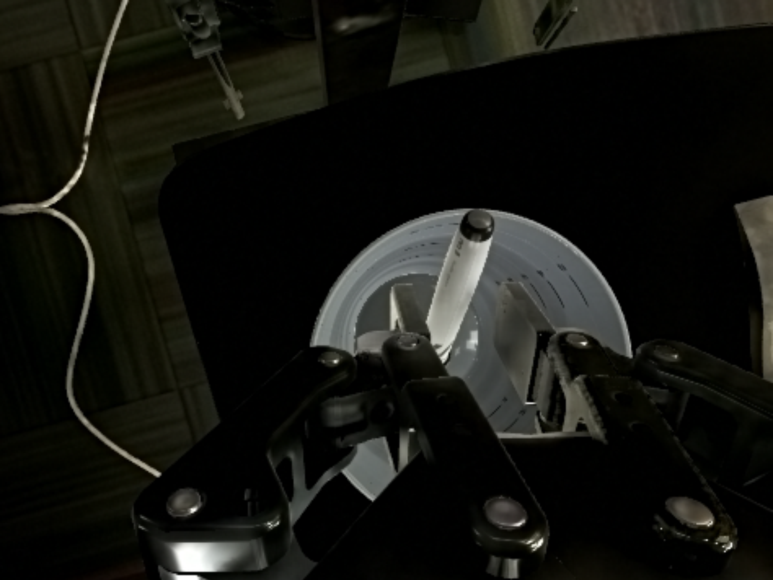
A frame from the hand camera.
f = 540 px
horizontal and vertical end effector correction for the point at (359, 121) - Left 0.027 m and up 0.045 m
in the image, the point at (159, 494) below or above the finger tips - Below
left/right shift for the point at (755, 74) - Right 0.166 m
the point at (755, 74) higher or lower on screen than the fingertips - Higher
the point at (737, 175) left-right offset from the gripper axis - Right 0.159 m
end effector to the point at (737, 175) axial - 0.111 m
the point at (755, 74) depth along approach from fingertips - 0.130 m
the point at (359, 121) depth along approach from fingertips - 0.121 m
